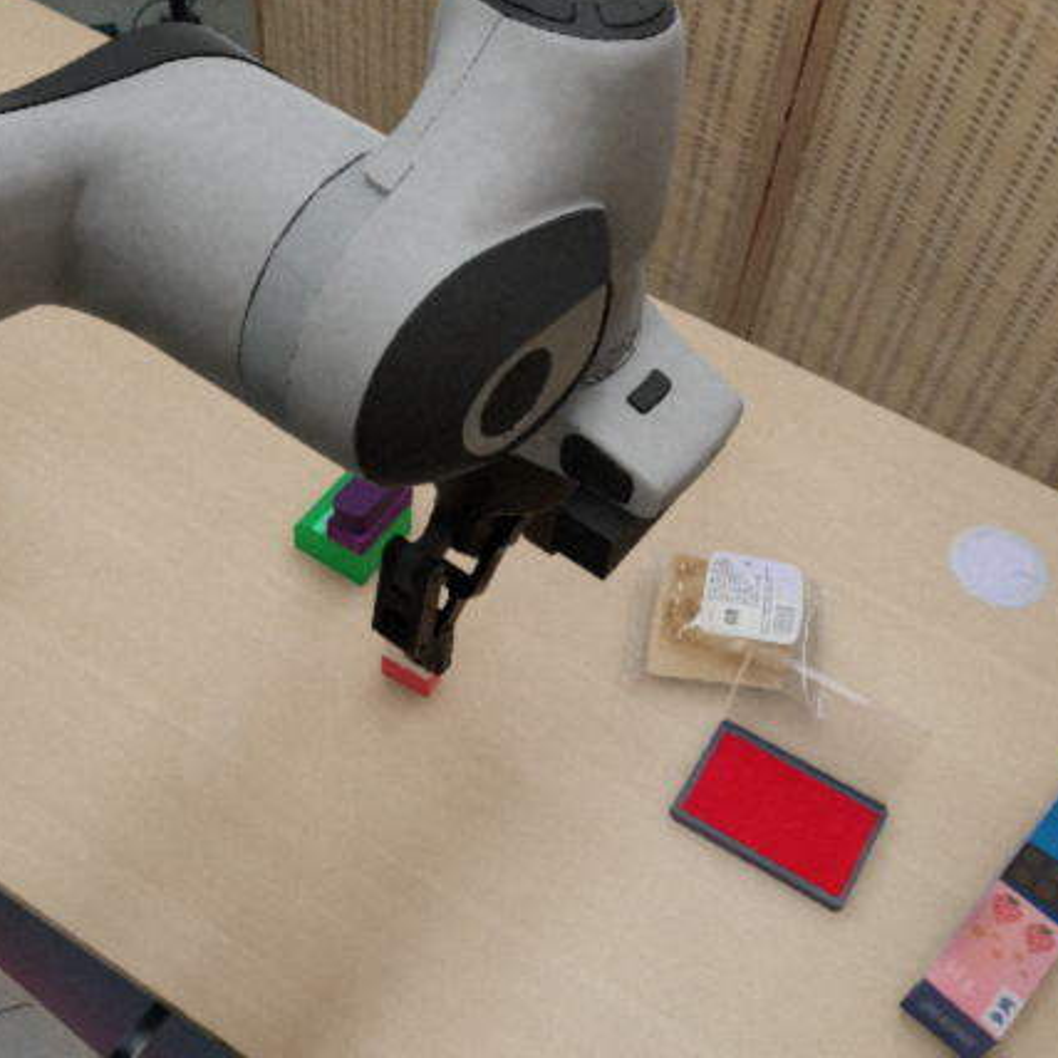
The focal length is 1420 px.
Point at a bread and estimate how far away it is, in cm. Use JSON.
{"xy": [685, 635], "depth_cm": 97.5}
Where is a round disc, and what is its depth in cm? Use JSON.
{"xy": [1017, 576], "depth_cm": 107.7}
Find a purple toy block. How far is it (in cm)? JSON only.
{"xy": [358, 499], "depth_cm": 98.1}
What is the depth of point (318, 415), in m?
0.411
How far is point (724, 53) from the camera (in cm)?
163.2
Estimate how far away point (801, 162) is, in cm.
164.1
